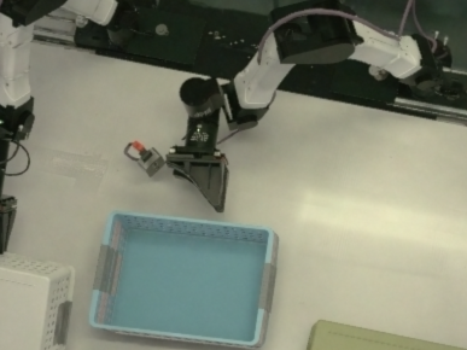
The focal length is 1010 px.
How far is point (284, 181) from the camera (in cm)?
192.8
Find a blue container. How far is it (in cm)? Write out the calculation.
Pixel: (223, 307)
Opposite edges: (96, 267), (268, 287)
Size in the image = sqrt((268 - 96)^2 + (287 - 267)^2) = 173 px
True size ≈ 30.3 cm
Distance from the camera = focal length * true size / size in the image = 1010 * 30.3 / 173 = 176.9 cm
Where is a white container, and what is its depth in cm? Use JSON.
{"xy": [6, 302], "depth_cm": 173.9}
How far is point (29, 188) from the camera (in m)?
1.950
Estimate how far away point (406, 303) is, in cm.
184.5
